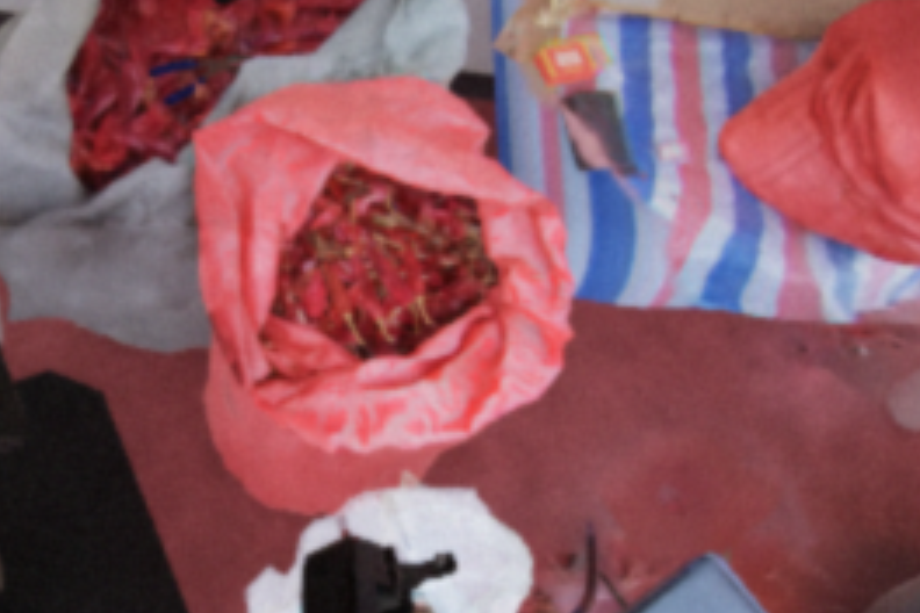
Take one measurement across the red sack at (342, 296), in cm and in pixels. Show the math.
Actual size: about 49.5 cm
Opposite edges: (202, 302), (574, 287)
Size in the image = sqrt((574 - 202)^2 + (302 - 287)^2) = 372 px
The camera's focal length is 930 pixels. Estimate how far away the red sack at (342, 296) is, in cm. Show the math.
Distance = focal length * actual size / size in the image = 930 * 49.5 / 372 = 123.8 cm
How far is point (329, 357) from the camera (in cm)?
122.4
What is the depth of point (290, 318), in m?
1.255
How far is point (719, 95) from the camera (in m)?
1.700
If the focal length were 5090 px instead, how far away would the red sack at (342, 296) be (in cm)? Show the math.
Distance = focal length * actual size / size in the image = 5090 * 49.5 / 372 = 677.3 cm
